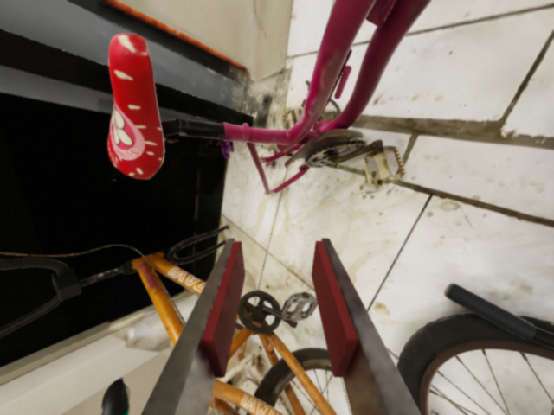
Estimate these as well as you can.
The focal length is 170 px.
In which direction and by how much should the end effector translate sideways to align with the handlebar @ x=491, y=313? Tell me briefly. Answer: 34.8 cm right, roughly.
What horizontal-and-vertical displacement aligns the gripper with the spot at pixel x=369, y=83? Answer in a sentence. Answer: Slide 13.8 cm right and 10.9 cm up.
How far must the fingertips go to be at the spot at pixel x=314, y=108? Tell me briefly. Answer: Something like 28.1 cm.
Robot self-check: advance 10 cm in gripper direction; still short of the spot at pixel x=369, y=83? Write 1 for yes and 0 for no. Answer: 1
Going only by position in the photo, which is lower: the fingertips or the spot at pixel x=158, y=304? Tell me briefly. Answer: The spot at pixel x=158, y=304 is lower in the photo.
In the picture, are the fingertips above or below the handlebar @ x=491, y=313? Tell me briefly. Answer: In the picture, the fingertips are above the handlebar @ x=491, y=313.
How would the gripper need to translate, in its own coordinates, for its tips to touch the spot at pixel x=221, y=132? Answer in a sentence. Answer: The fingertips need to go 10.0 cm left, 3.9 cm up and 27.0 cm forward.
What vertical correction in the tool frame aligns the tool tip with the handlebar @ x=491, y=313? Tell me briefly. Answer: 22.0 cm down.
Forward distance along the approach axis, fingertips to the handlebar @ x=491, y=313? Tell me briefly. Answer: 10.6 cm or so.
